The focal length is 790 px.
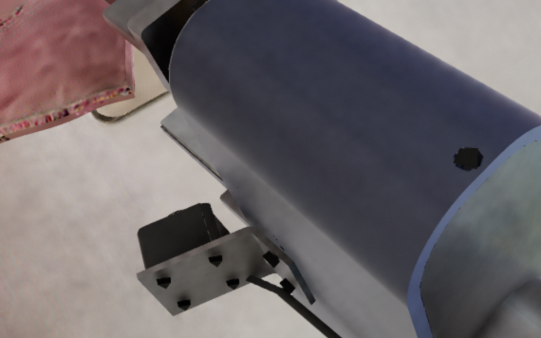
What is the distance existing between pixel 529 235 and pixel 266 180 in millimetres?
61

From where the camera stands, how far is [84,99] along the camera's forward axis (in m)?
0.253

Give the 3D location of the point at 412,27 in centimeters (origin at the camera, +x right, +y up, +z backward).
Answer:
(8.7, 8.8, -47.8)

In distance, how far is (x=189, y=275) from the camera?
0.768 feet

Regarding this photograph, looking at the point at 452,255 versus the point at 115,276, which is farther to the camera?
the point at 115,276

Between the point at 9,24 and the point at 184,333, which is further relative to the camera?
the point at 184,333

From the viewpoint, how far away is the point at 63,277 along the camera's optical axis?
428 mm

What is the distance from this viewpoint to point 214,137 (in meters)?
0.186

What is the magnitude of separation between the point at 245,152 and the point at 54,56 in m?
0.117

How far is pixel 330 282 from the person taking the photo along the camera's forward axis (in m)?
0.200

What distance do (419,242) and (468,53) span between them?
36.4 cm

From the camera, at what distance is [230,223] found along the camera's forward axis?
17.49 inches

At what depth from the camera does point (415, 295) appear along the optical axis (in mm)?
148

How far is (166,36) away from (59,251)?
0.852ft

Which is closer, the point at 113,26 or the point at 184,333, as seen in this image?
the point at 113,26

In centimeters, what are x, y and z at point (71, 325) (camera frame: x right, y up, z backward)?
(-10.3, -8.1, -42.5)

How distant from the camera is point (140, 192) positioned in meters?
0.440

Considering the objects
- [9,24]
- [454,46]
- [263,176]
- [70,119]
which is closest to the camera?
[263,176]

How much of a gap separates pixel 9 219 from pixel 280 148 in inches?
11.83

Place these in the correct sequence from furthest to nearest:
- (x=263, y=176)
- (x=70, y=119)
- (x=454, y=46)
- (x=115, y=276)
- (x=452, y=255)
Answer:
1. (x=454, y=46)
2. (x=115, y=276)
3. (x=70, y=119)
4. (x=263, y=176)
5. (x=452, y=255)

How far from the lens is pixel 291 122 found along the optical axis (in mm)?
161

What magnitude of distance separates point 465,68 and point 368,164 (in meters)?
0.351

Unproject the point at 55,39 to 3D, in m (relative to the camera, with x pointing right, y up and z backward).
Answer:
(-0.072, 0.043, -0.270)
